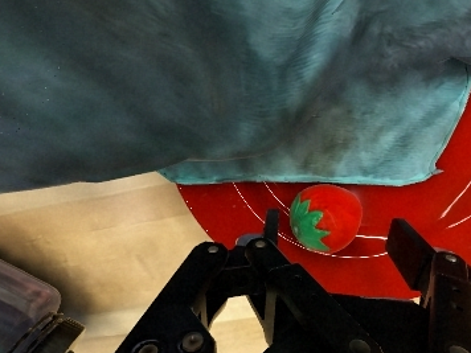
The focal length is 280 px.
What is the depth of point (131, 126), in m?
0.10
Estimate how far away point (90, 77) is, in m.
0.08
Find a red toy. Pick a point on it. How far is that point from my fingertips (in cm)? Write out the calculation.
Where the fingertips would meet: at (331, 224), depth ≈ 16.7 cm
Red toy: at (319, 228), depth ≈ 16.0 cm
Forward = object depth − fingertip depth = 16.0 − 16.7 = -0.7 cm
Right of the fingertips ≈ -0.8 cm
Down from the fingertips ≈ 0.2 cm
Distance = √(forward² + right² + down²) = √((-0.7)² + (-0.8)² + 0.2²) = 1.1 cm
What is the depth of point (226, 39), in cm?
12.1
